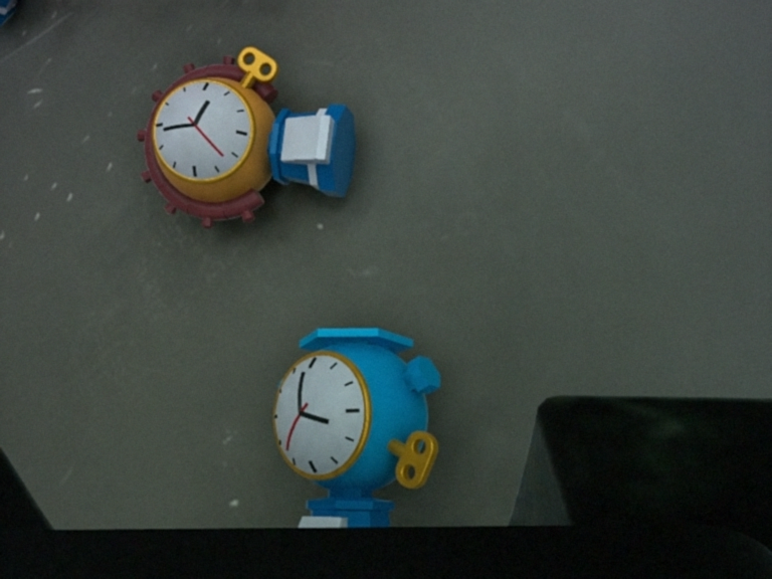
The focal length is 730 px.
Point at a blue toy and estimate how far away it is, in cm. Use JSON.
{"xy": [338, 425], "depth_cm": 13.1}
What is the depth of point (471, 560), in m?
0.026
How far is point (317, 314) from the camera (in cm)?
18.0
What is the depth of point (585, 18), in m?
0.162
